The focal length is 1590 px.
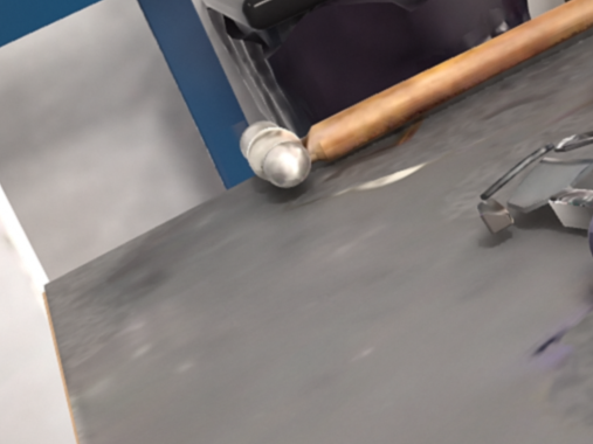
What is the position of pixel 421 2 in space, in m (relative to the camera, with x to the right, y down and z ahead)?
(0.194, -0.340, 2.470)

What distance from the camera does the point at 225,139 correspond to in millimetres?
2521

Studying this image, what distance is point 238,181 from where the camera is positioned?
253.9 cm

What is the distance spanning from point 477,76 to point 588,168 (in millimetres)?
215

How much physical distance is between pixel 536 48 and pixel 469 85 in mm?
39

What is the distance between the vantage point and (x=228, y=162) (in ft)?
8.30

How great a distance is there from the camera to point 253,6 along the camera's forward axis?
2.39m

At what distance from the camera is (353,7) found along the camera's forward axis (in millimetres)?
2427

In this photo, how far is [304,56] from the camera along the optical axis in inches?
96.11

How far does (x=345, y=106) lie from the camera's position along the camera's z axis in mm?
2490

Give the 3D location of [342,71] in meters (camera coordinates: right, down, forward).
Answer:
(0.071, -0.234, 2.470)

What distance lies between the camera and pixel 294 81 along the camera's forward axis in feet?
8.06

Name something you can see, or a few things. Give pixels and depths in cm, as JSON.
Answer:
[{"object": "ball peen hammer", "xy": [546, 33], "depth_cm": 81.9}]

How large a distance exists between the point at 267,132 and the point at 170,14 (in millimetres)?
1669

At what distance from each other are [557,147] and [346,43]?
1828 millimetres
